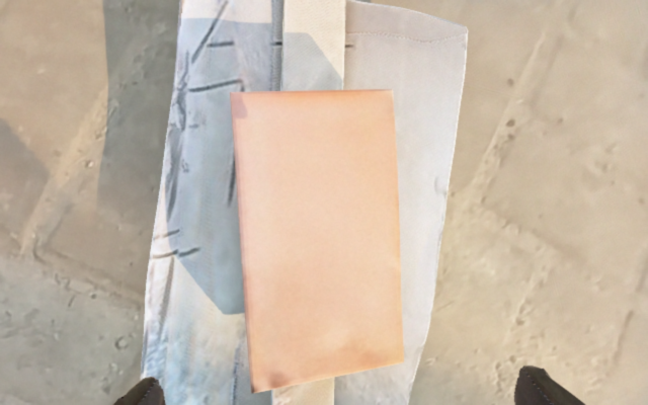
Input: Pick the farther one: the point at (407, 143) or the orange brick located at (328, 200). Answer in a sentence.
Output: The point at (407, 143) is deeper.
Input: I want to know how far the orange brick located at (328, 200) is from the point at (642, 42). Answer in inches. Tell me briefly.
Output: Just about 17.3 inches.
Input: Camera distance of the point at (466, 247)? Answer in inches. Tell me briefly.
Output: About 13.7 inches.
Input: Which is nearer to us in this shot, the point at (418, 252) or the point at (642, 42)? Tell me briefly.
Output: The point at (418, 252), it seems.
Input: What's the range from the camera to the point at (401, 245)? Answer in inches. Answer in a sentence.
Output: The point at (401, 245) sits about 9.9 inches away.
